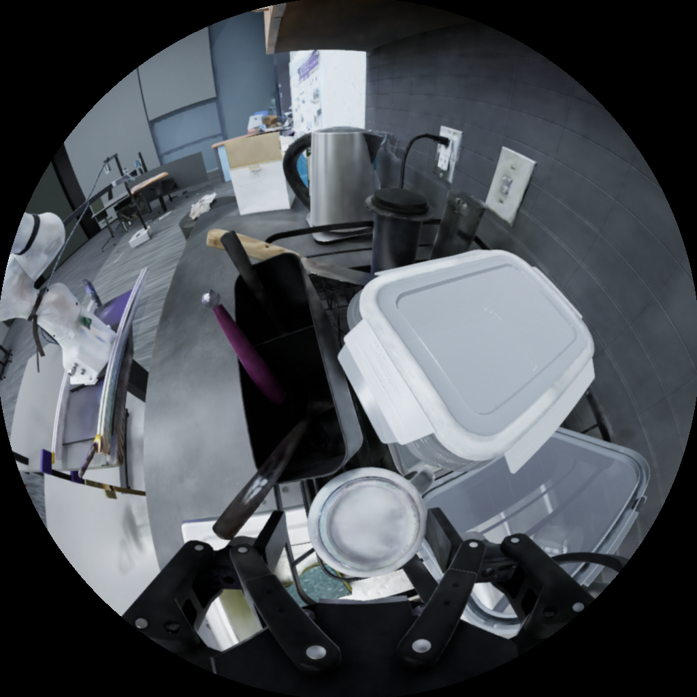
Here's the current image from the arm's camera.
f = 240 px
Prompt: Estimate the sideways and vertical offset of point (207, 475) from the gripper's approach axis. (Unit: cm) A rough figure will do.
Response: Left by 18 cm; down by 4 cm

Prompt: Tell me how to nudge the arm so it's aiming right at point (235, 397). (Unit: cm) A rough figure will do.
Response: Left by 16 cm; up by 6 cm

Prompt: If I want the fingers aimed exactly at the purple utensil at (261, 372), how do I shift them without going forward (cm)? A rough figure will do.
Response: Left by 6 cm; up by 9 cm

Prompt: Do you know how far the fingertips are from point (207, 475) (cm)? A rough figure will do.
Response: 22 cm

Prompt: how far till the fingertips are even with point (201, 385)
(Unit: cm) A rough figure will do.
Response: 18 cm

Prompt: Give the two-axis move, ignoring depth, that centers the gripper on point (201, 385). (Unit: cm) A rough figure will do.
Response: Left by 22 cm; up by 7 cm

